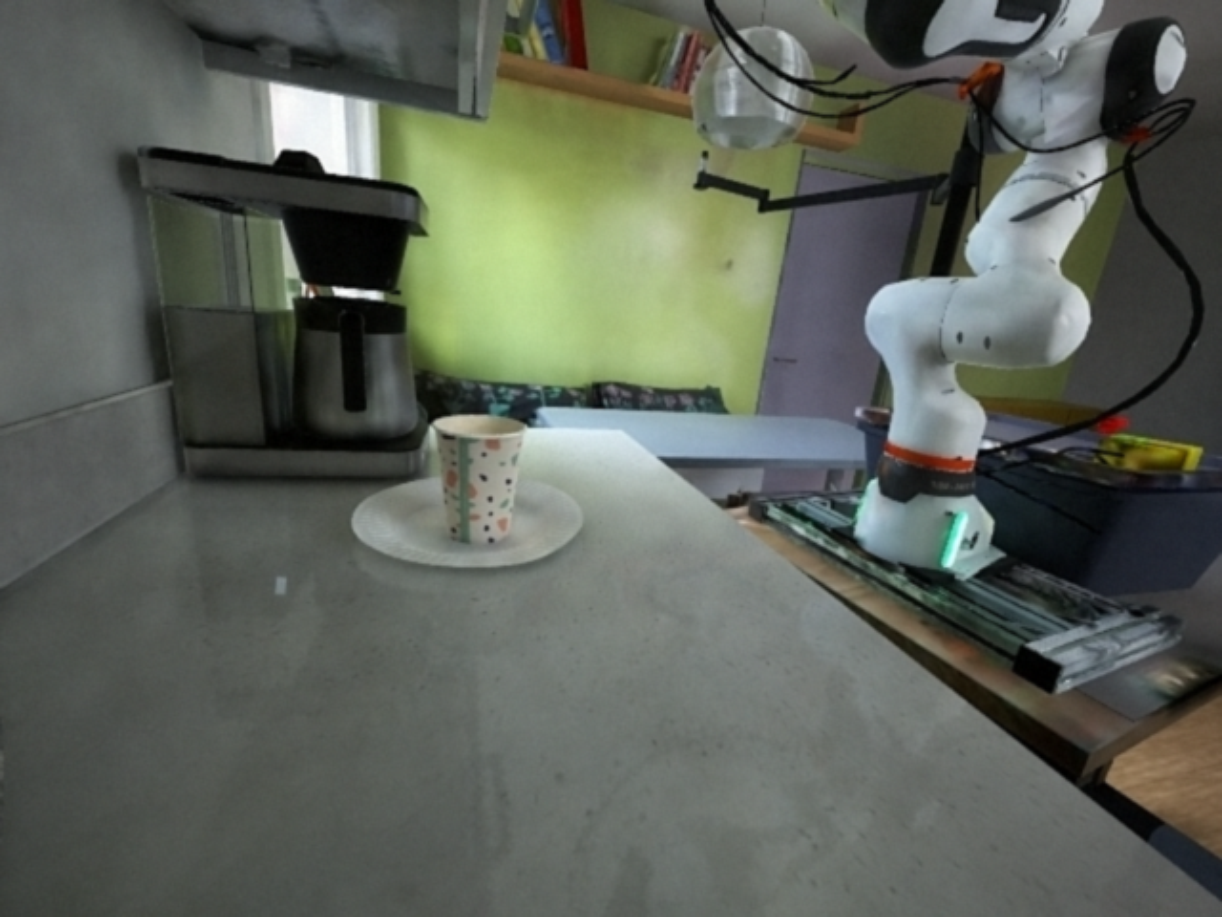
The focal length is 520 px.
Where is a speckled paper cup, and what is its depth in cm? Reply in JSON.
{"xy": [470, 469], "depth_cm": 46.4}
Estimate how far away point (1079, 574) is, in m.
0.728
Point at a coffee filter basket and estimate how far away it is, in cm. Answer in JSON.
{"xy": [354, 247], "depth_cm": 59.3}
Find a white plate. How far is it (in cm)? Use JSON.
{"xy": [388, 528], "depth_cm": 49.9}
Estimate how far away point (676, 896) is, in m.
0.211
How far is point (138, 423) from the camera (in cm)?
52.7
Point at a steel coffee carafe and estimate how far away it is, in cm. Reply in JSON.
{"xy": [337, 369], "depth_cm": 62.7}
